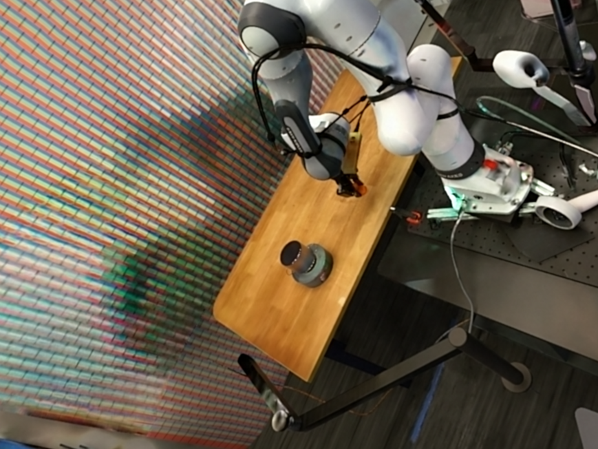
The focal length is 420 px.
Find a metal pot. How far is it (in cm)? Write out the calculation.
Location: (304, 256)
Edges: (280, 255), (313, 262)
Span in the image = sqrt((313 - 280)^2 + (262 - 255)^2) = 34 px
True span: about 11.1 cm
Distance = focal length * true span / span in the image = 420 * 11.1 / 34 = 137.1 cm
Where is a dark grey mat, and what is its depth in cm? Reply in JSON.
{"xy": [541, 237], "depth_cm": 98.6}
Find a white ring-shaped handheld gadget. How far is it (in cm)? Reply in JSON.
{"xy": [555, 214], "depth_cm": 94.8}
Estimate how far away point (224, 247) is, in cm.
186.6
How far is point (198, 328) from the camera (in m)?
1.827
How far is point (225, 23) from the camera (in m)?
1.719
